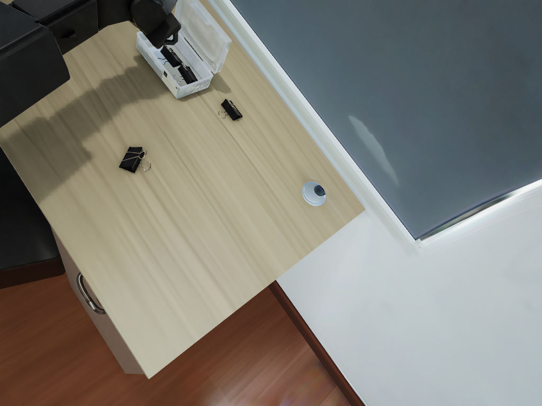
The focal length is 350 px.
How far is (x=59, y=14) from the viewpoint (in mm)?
479

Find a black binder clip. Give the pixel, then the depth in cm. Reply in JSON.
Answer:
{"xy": [232, 112], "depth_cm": 81.4}

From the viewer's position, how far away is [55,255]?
99.5 cm

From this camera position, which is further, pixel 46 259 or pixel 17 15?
pixel 46 259

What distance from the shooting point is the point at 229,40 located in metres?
0.72

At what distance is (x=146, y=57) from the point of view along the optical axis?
77.8 cm

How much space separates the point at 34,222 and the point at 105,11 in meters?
0.72

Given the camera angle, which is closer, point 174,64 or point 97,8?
point 97,8

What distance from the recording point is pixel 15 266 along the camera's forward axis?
947 millimetres

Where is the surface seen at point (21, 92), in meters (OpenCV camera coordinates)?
(-0.321, -0.143, 0.448)

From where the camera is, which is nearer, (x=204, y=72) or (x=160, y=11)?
(x=160, y=11)

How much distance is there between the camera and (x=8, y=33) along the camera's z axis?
422 mm

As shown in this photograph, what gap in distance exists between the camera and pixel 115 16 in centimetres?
57.2

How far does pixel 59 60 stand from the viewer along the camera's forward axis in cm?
47.4

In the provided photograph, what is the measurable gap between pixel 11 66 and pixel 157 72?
38.3 centimetres

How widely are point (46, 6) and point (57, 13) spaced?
0.01m

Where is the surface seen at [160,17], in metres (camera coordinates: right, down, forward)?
(-0.199, -0.336, 0.628)

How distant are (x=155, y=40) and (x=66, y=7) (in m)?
0.20
